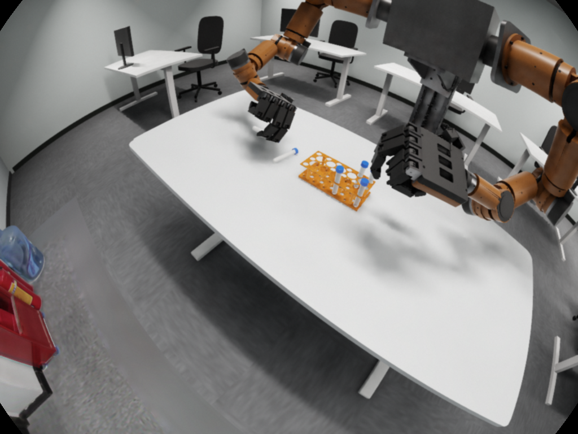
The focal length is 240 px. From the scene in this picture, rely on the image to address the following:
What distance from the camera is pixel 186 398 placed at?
0.821 m

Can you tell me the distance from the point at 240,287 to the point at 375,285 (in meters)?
0.897

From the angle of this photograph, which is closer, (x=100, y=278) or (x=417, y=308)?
(x=417, y=308)

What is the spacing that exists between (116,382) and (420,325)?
138.7 cm

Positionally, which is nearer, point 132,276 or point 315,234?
point 315,234

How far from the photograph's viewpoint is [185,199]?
0.629 meters

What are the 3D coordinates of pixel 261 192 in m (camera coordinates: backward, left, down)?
(-0.667, 0.078, -0.068)

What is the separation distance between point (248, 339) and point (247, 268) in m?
0.409

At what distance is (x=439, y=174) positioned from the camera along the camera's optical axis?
353 mm

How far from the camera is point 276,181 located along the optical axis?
702 millimetres

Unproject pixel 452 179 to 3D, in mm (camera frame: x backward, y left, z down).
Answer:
(-358, -300, -69)

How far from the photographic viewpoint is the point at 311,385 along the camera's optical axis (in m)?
0.931

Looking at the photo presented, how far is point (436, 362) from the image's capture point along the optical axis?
1.262 ft

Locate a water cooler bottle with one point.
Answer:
[29, 257]

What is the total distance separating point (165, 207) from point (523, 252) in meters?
2.066

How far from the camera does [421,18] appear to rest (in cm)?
46.9

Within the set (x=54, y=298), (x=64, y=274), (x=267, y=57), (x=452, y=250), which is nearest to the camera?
(x=452, y=250)

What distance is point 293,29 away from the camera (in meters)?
0.771

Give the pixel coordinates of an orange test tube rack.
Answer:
[353, 191]
